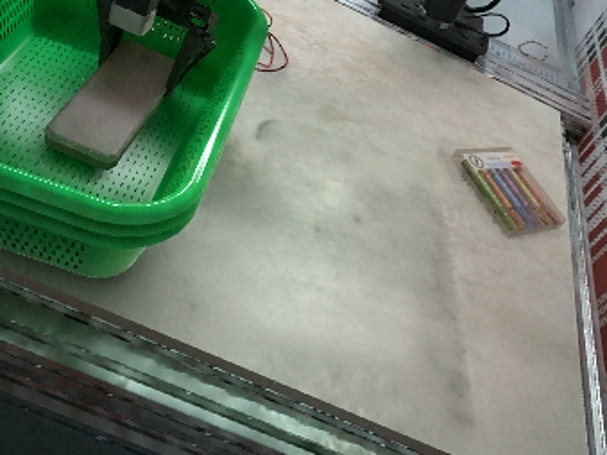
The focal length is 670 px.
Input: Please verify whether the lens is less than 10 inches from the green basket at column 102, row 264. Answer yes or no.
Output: No
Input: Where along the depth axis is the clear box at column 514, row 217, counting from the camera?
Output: 32.6 inches
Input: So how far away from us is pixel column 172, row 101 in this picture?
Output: 28.5 inches
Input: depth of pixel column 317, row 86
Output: 35.2 inches
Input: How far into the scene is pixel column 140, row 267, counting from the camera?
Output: 24.1 inches
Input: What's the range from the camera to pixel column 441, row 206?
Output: 32.3 inches
